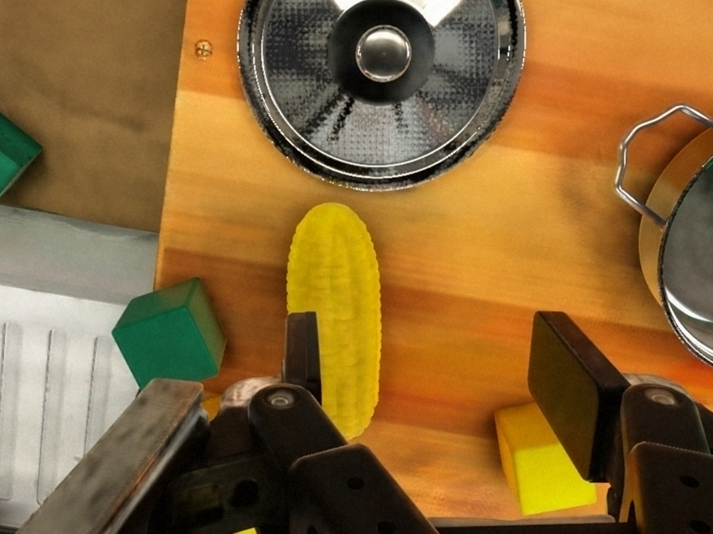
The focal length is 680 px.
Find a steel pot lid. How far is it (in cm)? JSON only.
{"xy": [376, 14], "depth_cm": 23.0}
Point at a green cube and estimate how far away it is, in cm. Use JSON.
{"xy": [4, 156], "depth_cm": 32.4}
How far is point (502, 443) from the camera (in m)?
0.273
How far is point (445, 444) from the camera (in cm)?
28.7
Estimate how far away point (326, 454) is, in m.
0.098
